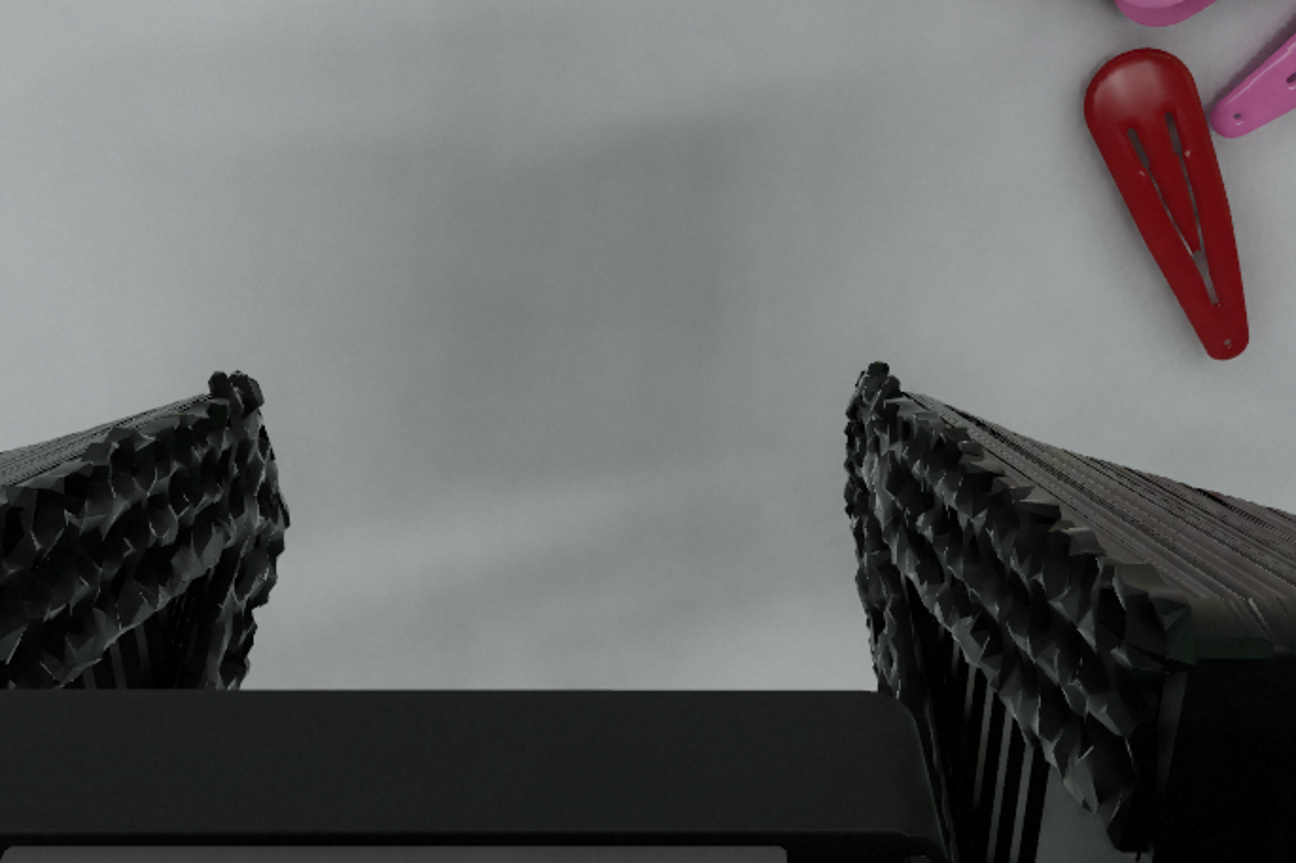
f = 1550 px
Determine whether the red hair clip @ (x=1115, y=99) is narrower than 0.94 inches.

Yes.

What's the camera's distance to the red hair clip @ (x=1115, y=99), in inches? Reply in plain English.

The distance from the camera to the red hair clip @ (x=1115, y=99) is 7.2 inches.

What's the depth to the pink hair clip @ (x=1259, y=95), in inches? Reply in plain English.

The camera depth at the pink hair clip @ (x=1259, y=95) is 7.2 inches.

